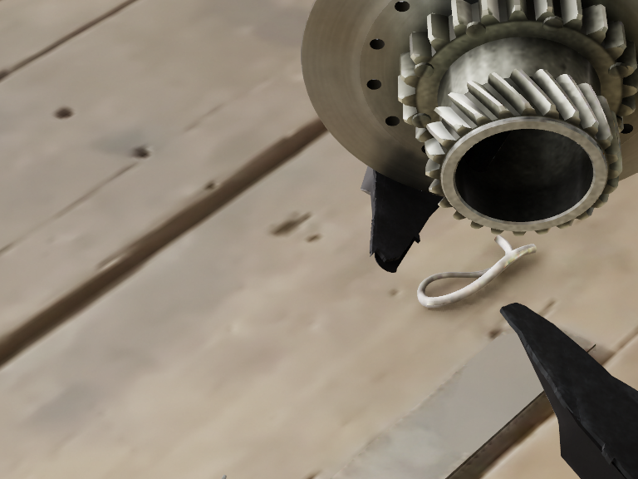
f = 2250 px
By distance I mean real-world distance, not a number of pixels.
* **est. distance point (x=614, y=438) to point (x=615, y=402):** 0.5 in
* **point (x=574, y=10) distance from viewpoint:** 21.3 in
* **depth to point (x=615, y=402):** 20.5 in
